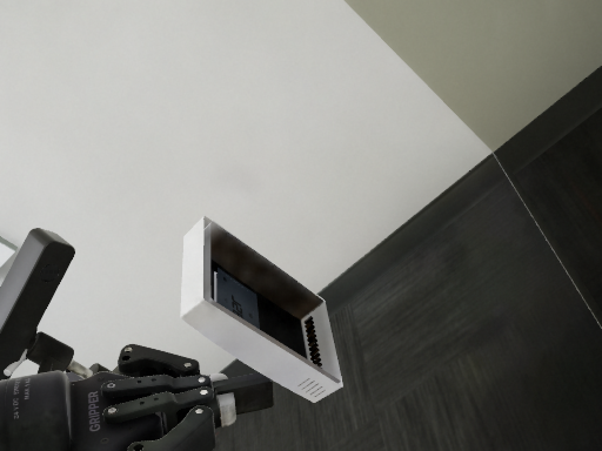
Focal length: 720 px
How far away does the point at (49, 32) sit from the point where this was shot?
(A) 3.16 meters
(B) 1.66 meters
B
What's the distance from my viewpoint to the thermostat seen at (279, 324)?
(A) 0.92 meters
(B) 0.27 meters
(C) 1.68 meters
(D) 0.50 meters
D
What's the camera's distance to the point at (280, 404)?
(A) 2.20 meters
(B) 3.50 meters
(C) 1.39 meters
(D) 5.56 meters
A
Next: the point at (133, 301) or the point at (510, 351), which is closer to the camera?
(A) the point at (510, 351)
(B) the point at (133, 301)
A
